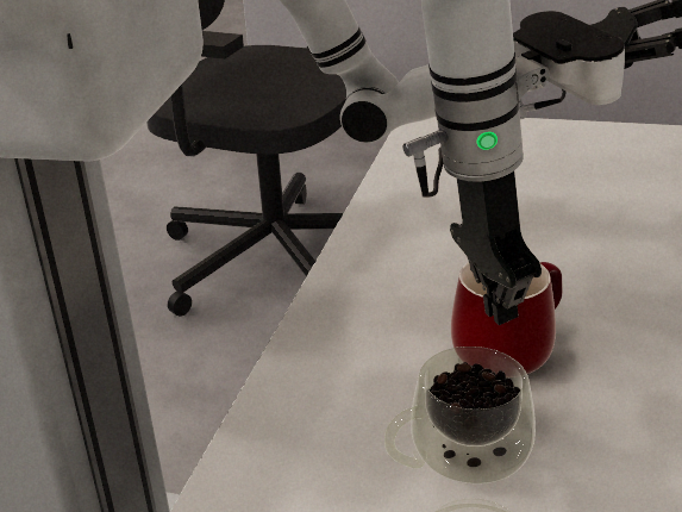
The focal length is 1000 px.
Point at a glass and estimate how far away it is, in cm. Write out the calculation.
Position in the image: (486, 438)
Opposite edges: (447, 478), (485, 347)
Apparent size = √((485 - 447)² + (478 - 347)²) = 136 px
Real size ≈ 11.1 cm
Depth = focal length × real size / apparent size = 1000 × 11.1 / 136 = 81.6 cm
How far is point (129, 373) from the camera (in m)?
1.14
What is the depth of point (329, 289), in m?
1.06
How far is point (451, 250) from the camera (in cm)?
109.9
